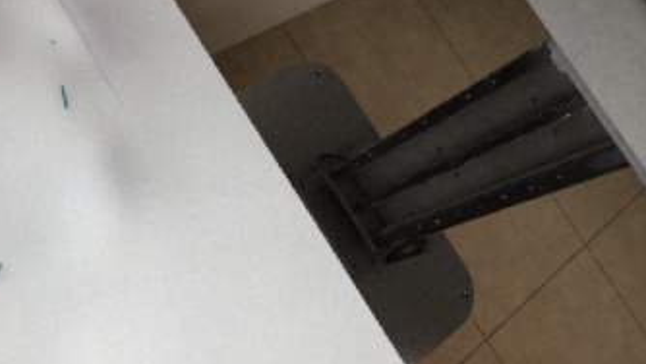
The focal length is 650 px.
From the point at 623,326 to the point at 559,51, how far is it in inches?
64.96

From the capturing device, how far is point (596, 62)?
361 millimetres

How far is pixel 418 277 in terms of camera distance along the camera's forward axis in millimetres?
1106

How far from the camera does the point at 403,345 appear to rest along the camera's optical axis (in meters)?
1.054

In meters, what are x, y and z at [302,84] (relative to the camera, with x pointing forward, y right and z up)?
(1.107, -0.043, 0.169)

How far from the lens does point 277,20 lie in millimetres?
1551

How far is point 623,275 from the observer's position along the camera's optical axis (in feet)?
6.246

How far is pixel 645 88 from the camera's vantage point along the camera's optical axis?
1.150 feet

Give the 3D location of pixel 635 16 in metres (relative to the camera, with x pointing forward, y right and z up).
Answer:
(0.336, 0.145, 0.080)

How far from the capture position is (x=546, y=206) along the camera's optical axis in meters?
1.844

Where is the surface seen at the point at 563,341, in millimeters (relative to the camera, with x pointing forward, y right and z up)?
(1731, 573, -390)

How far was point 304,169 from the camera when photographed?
106.0cm

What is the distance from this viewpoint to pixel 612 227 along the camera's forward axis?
6.365 ft

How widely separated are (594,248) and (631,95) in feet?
5.369
